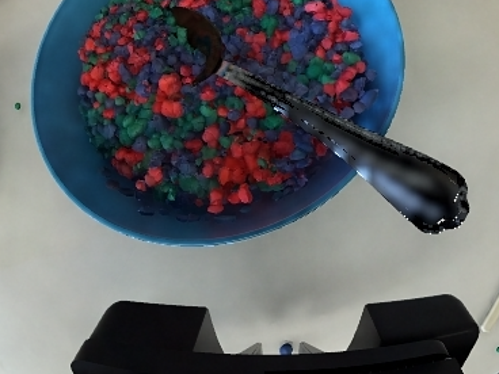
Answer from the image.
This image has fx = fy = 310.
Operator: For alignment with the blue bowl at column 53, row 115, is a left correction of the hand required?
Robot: Yep.
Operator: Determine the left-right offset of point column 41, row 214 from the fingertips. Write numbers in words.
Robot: Left by seven inches.
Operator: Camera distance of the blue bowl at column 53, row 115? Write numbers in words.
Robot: Five inches.
